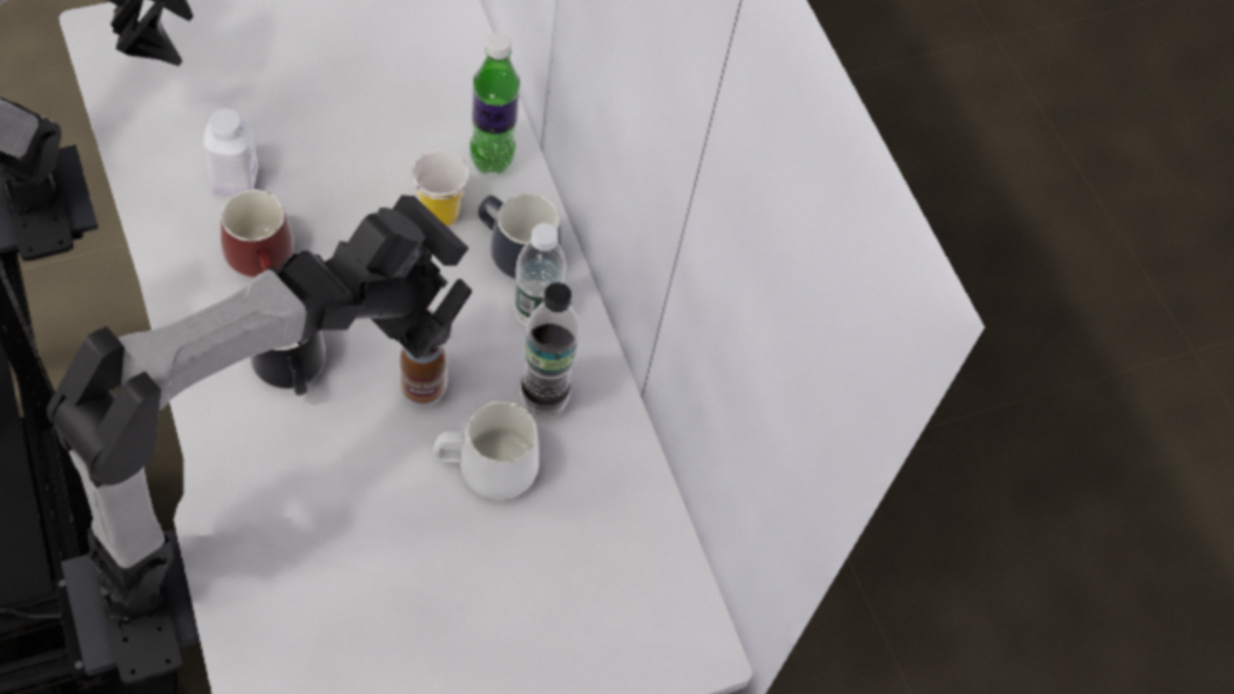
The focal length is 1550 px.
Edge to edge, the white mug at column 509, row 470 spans 0.11 m.
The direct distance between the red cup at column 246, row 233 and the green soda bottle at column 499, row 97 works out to 0.38 m.
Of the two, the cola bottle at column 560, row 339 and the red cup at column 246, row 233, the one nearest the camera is the cola bottle.
